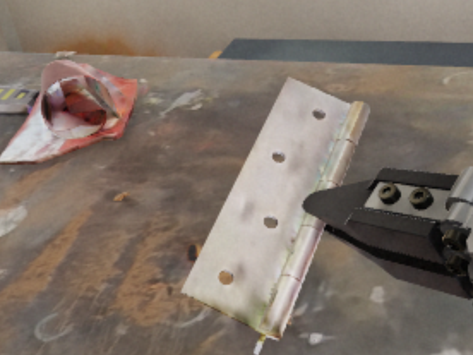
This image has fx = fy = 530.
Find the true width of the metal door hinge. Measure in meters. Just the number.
0.035

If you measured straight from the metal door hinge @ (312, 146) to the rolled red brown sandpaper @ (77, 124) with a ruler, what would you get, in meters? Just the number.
0.479

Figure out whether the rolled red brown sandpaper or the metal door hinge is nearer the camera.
metal door hinge

